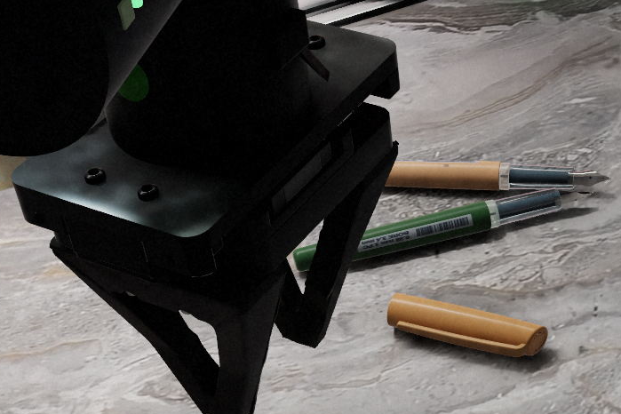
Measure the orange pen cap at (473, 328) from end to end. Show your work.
Physical span: about 5.9 cm
Opposite edges: (388, 309), (543, 344)
Span in pixels = sqrt((543 - 388)^2 + (344 - 309)^2) = 159 px
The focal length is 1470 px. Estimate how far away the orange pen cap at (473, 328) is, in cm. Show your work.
Depth = focal length * physical span / span in pixels = 1470 * 5.9 / 159 = 54.5 cm
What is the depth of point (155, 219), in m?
0.373
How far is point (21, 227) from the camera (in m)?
0.612
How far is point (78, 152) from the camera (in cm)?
39.8
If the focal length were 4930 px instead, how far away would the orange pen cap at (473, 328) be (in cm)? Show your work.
Depth = focal length * physical span / span in pixels = 4930 * 5.9 / 159 = 182.9 cm
